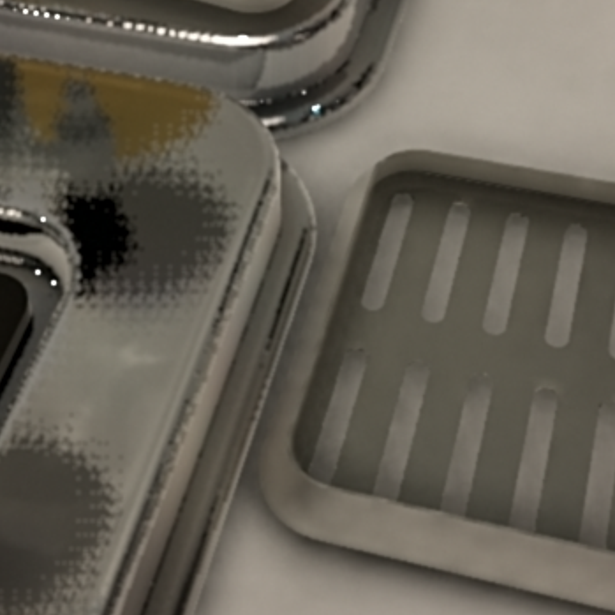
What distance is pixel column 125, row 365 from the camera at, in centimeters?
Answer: 24.0 cm.
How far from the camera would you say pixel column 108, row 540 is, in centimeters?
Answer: Looks like 21.7 cm.
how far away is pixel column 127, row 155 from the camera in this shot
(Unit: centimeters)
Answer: Depth: 27.5 cm.
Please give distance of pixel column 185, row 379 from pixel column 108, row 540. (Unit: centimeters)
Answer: They're about 3.5 cm apart.
